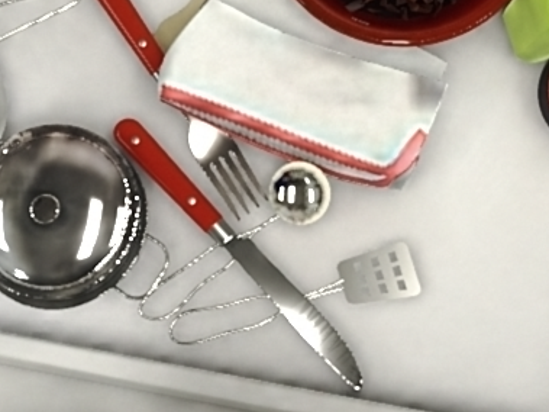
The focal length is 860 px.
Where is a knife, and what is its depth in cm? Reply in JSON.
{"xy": [297, 303], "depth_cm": 50.4}
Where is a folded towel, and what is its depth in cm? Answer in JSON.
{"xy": [264, 61], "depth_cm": 50.8}
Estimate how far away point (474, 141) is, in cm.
53.1
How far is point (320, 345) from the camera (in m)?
0.498
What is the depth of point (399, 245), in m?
0.511
